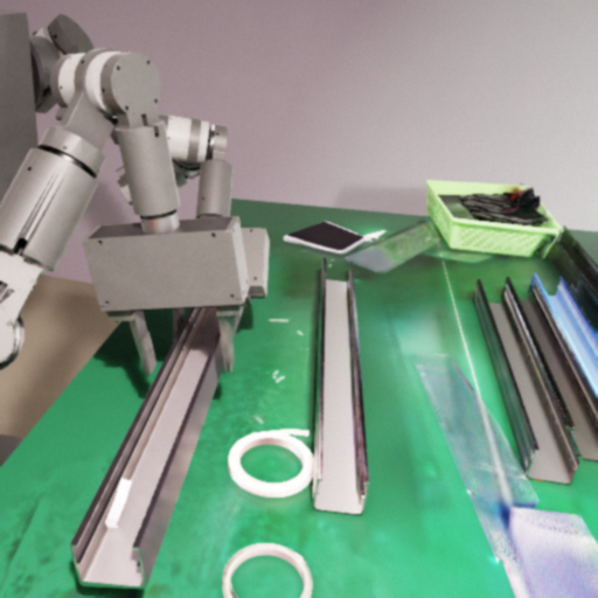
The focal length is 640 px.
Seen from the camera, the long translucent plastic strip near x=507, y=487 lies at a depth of 77.5 cm.
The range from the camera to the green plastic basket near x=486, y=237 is 144.5 cm.
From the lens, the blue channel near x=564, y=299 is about 122.2 cm away.
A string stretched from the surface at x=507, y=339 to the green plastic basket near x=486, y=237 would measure 40.5 cm.
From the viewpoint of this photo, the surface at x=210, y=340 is 88.5 cm away.
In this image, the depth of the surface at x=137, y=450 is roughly 66.1 cm.
